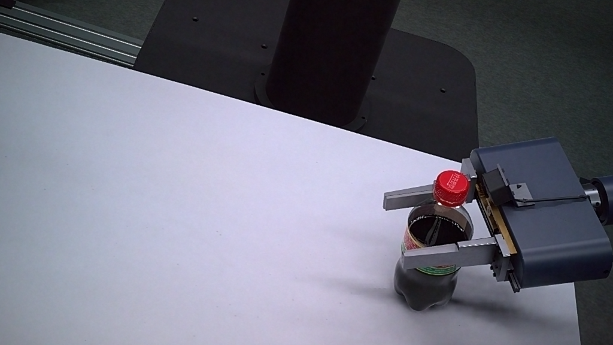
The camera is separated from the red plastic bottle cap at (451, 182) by 0.89 m.
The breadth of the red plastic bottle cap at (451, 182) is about 0.03 m.
